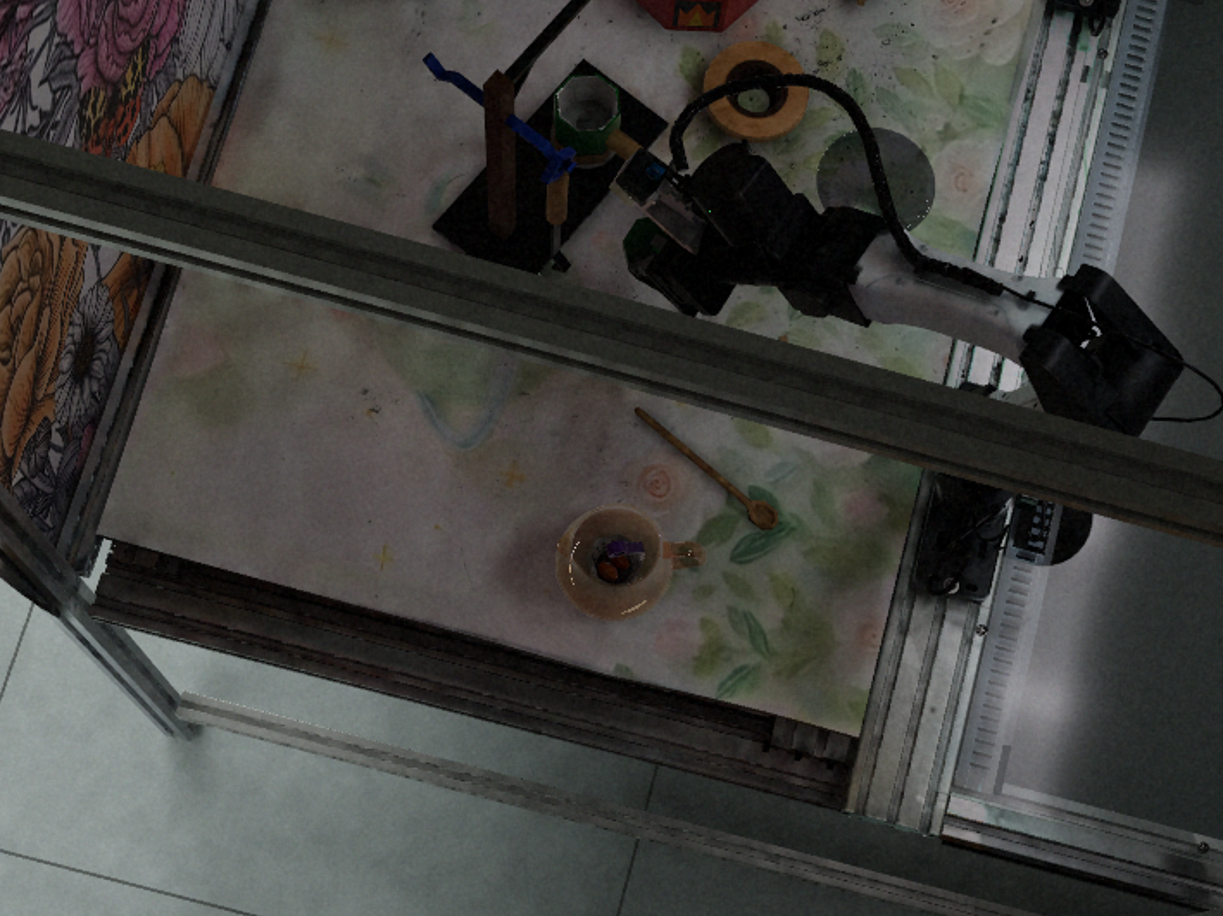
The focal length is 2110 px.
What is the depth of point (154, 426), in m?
1.894
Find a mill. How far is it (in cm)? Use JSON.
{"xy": [597, 135], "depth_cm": 193.2}
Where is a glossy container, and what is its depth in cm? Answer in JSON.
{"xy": [659, 549], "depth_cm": 182.6}
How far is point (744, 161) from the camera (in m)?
1.672
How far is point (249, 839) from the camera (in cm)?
257.6
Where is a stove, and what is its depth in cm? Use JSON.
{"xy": [675, 6], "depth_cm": 199.8}
